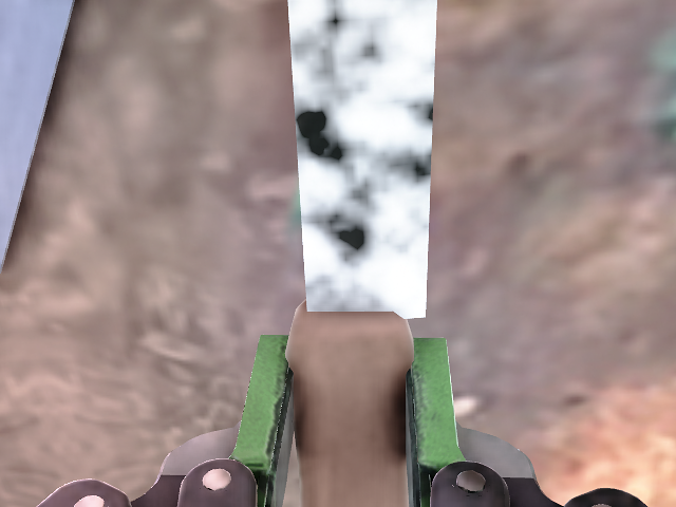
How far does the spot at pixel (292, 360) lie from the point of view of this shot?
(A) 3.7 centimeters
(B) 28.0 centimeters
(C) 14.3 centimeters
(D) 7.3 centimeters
C
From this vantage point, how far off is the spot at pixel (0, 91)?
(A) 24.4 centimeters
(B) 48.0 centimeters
A
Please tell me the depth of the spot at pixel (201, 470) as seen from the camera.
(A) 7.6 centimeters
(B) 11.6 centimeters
B
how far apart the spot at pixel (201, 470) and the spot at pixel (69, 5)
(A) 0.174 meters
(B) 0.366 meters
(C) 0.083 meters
A
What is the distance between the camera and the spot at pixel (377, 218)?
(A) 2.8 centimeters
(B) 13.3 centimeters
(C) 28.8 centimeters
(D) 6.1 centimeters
B
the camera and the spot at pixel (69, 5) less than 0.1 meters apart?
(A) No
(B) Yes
A
